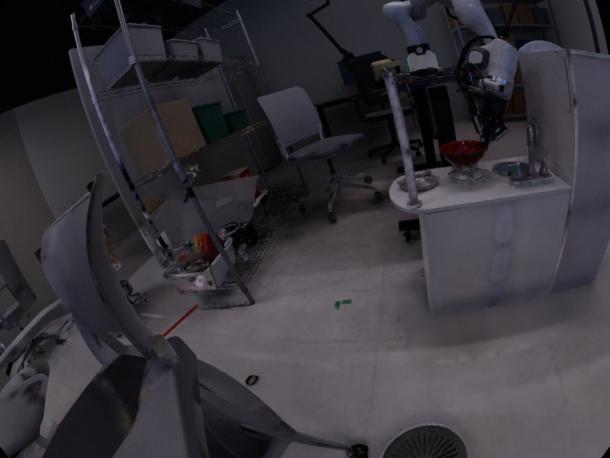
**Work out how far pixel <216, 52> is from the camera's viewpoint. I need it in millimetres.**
1321 mm.

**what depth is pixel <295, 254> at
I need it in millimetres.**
1512 mm.

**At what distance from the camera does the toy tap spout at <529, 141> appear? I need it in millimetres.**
490 mm.

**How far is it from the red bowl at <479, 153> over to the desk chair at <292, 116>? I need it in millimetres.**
1571 mm.

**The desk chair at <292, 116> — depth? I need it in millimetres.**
1892 mm.

